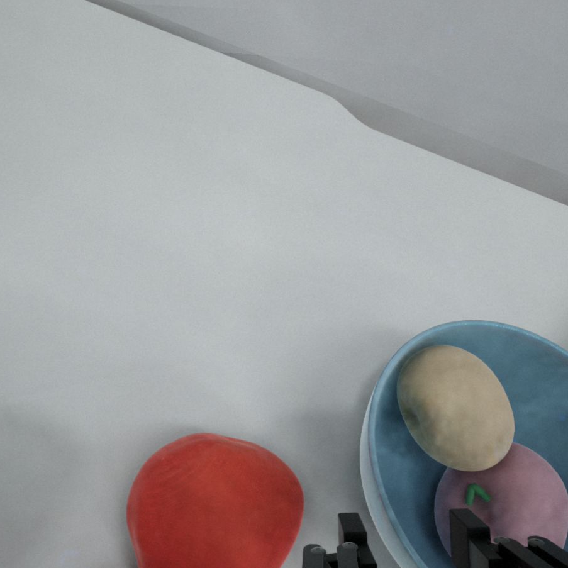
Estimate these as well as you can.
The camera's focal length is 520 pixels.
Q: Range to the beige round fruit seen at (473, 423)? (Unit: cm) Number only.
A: 24.5
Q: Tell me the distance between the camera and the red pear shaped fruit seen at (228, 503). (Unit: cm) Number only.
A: 21.9
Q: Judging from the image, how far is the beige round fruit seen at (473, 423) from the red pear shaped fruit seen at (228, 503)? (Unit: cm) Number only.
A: 11.9
